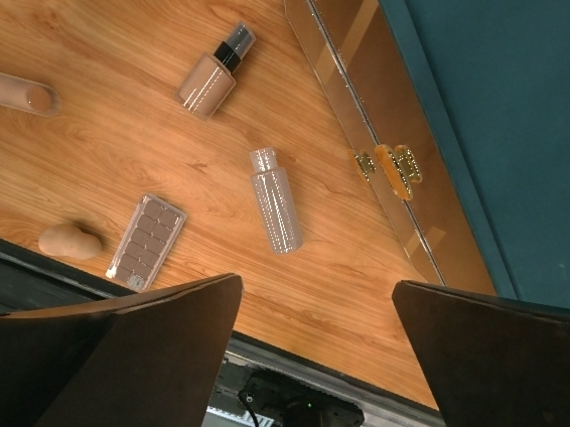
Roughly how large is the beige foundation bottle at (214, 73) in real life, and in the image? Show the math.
Physical span ~ 7.0 cm
Edges: (187, 110), (232, 50)
Span in pixels = sqrt((232 - 187)**2 + (110 - 50)**2) = 75 px
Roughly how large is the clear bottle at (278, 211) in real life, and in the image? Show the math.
Physical span ~ 9.4 cm
Edges: (266, 170), (290, 252)
Span in pixels = sqrt((290 - 266)**2 + (252 - 170)**2) = 85 px
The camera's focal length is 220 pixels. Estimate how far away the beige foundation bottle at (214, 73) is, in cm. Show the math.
Depth = focal length * physical span / span in pixels = 220 * 7.0 / 75 = 20.5 cm
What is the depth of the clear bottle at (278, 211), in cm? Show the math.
Depth = focal length * physical span / span in pixels = 220 * 9.4 / 85 = 24.3 cm
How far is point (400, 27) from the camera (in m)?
0.088
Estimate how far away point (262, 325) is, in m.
0.325
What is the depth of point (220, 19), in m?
0.223
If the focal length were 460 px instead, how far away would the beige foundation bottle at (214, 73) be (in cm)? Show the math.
Depth = focal length * physical span / span in pixels = 460 * 7.0 / 75 = 42.9 cm
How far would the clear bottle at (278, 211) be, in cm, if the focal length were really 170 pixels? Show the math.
Depth = focal length * physical span / span in pixels = 170 * 9.4 / 85 = 18.8 cm
